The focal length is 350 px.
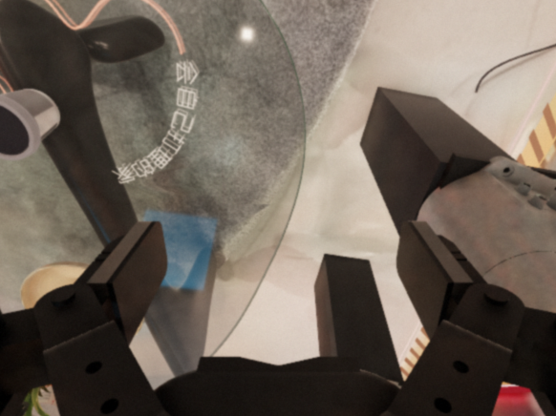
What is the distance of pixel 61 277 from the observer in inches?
22.65

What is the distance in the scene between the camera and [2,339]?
0.259ft

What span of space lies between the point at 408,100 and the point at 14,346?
753 millimetres

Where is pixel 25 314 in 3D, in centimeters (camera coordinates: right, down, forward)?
(-6.1, 2.6, 8.6)

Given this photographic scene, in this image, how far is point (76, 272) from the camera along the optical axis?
1.864 feet

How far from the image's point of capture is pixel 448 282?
0.088 metres

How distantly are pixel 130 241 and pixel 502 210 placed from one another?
0.410 m

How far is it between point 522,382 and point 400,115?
591 mm

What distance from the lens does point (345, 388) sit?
6.2 cm

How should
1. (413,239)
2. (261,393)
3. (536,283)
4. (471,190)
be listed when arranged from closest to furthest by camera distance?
(261,393), (413,239), (536,283), (471,190)

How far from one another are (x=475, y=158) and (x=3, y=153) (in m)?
0.551

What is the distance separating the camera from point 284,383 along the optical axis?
0.063m

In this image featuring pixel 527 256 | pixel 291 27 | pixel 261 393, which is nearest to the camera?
pixel 261 393

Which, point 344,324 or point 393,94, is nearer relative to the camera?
point 393,94

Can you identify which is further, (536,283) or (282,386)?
(536,283)

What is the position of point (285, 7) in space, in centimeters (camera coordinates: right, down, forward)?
(1.5, -39.8, 68.7)

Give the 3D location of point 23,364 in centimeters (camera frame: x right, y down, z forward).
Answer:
(-5.7, 3.5, 8.0)

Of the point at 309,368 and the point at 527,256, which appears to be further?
the point at 527,256

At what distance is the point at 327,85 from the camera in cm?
76.9

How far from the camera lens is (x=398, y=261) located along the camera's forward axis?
0.416ft

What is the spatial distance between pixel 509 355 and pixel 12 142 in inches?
18.33

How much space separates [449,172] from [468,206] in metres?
0.052

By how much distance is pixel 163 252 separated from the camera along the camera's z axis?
128mm
